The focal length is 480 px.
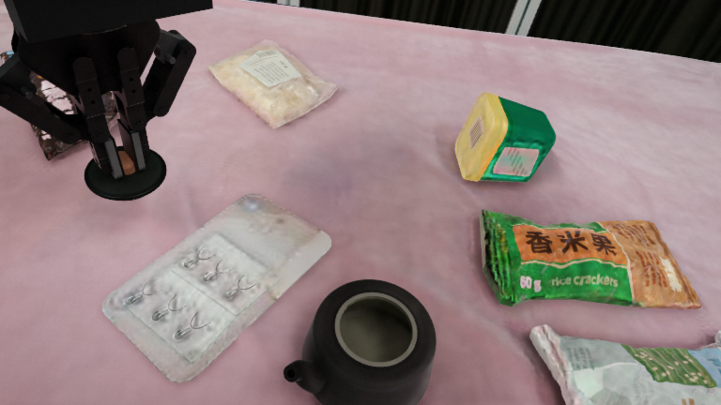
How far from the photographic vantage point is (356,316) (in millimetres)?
400

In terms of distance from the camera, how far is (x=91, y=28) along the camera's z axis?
0.23 m

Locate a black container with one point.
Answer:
[369, 341]

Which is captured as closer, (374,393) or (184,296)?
(374,393)

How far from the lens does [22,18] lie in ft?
0.68

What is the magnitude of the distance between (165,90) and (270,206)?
0.530ft

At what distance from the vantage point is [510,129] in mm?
496

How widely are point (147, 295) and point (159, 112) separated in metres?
0.14

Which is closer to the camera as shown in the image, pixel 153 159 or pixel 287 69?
pixel 153 159

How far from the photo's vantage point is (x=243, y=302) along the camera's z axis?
39.2 cm

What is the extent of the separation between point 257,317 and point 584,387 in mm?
257

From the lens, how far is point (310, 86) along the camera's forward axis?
0.61 meters

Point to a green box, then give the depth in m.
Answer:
[532, 129], 0.505 m

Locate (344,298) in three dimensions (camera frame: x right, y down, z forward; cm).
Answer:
(-1.2, 7.0, 35.2)

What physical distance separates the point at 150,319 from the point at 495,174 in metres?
0.37

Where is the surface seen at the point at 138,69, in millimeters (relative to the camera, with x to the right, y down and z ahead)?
(-147, -88, 321)

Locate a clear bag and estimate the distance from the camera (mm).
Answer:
[277,81], 587 mm

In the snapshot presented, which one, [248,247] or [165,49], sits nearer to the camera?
[165,49]

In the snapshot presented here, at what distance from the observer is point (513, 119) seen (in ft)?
1.65

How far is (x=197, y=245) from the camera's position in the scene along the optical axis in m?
0.43
